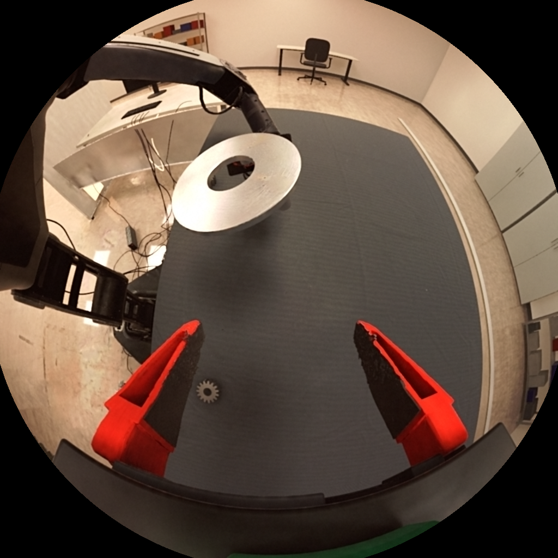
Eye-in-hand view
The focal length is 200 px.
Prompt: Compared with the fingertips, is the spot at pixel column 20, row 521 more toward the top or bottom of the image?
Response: Bottom.

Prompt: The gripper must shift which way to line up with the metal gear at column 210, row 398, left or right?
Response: left

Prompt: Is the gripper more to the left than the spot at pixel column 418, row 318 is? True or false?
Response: True.

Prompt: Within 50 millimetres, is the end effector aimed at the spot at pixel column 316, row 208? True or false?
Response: False.

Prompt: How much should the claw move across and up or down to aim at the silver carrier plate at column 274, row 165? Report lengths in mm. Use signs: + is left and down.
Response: [2, -92]

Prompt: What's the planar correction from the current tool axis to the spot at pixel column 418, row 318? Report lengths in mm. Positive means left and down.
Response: [-332, 179]

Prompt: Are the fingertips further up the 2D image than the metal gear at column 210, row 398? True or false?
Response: True.

